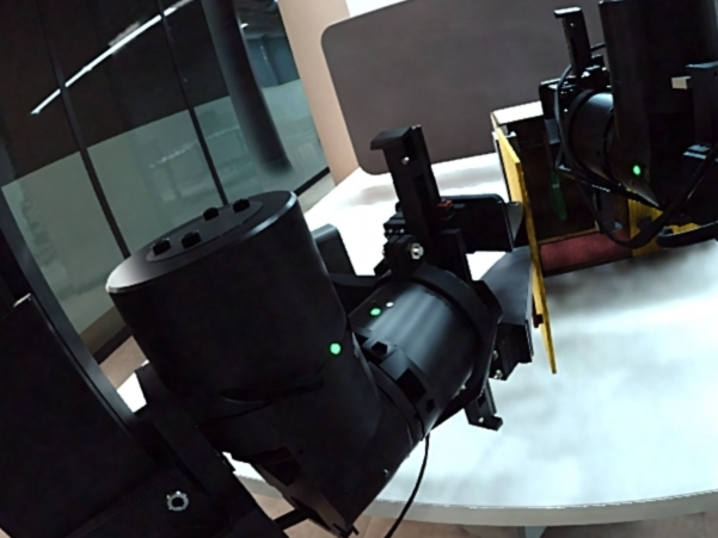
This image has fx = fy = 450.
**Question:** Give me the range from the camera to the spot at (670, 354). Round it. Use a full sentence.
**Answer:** The scene depth at the spot at (670, 354) is 11 in.

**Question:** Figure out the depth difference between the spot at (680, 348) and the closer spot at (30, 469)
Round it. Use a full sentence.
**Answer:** The spot at (680, 348) is more remote from the camera than the spot at (30, 469) by 7 in.

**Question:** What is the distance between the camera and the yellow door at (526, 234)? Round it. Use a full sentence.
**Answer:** Relative to the camera, the yellow door at (526, 234) sits at a depth of 10 in.

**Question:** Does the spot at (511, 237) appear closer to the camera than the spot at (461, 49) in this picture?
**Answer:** yes

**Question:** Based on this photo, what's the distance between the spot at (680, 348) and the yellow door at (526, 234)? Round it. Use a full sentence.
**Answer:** The distance of the spot at (680, 348) from the yellow door at (526, 234) is about 6 in.

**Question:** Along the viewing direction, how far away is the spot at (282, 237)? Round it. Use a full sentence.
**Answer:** The depth of the spot at (282, 237) is 4 in.

